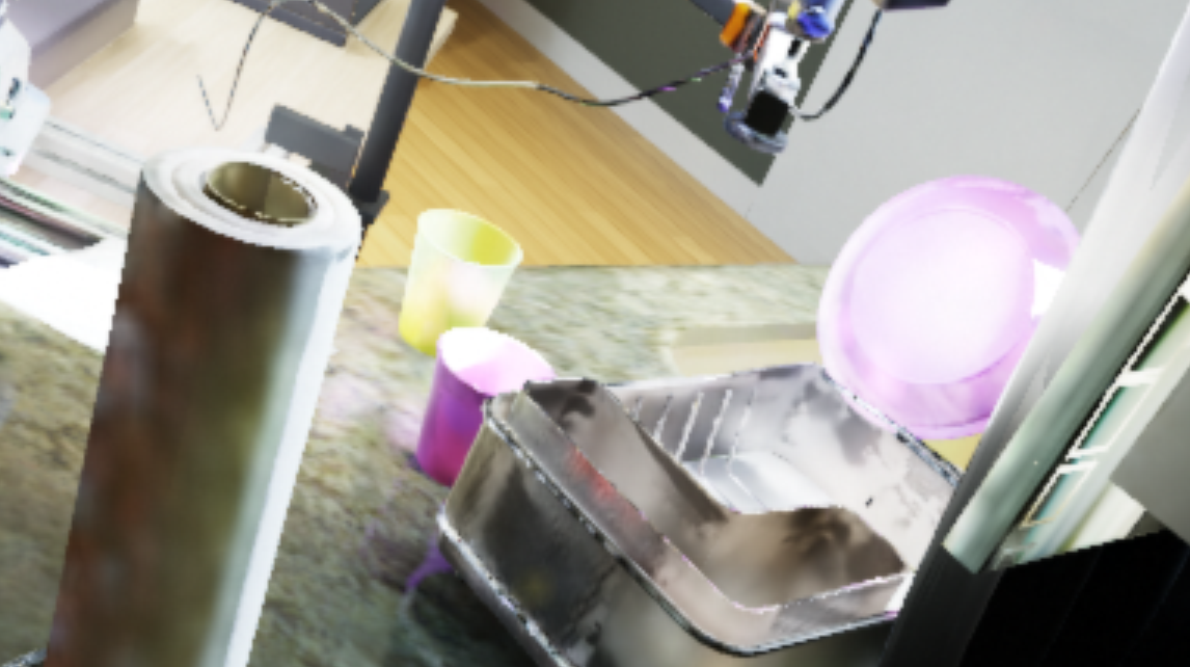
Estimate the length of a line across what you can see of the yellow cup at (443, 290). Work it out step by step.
Actual size ≈ 11.1 cm
Edge pixels: (415, 348), (480, 218)
Size in the image = √((480 - 415)² + (348 - 218)²) = 145 px
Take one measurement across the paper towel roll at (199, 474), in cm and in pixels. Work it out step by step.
Actual size ≈ 8.0 cm
Edge pixels: (84, 451), (289, 493)
Size in the image = √((289 - 84)² + (493 - 451)²) = 209 px
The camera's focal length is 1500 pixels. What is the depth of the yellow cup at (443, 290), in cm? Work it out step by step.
Depth = focal length × actual size / size in the image = 1500 × 11.1 / 145 = 114.8 cm
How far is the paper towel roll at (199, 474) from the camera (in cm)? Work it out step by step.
Depth = focal length × actual size / size in the image = 1500 × 8.0 / 209 = 57.4 cm
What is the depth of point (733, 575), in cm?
84.8
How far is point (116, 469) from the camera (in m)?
0.568
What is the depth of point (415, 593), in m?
0.876
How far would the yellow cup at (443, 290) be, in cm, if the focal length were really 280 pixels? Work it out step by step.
Depth = focal length × actual size / size in the image = 280 × 11.1 / 145 = 21.4 cm
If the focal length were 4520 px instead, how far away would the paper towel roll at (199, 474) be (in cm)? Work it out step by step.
Depth = focal length × actual size / size in the image = 4520 × 8.0 / 209 = 173.0 cm
